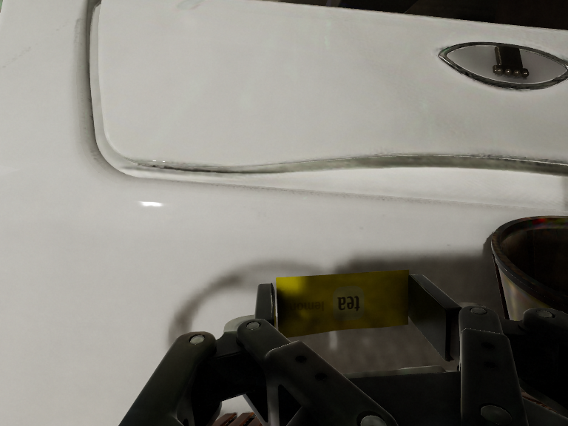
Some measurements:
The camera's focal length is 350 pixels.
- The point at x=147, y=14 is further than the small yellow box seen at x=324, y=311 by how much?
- Around 7.4 cm.
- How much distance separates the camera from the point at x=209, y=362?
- Around 10.8 cm.
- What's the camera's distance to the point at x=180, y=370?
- Around 9.8 cm.
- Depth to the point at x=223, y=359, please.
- Around 11.0 cm.
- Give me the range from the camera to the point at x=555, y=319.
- Around 11.0 cm.
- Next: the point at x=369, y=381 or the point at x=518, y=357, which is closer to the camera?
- The point at x=369, y=381.
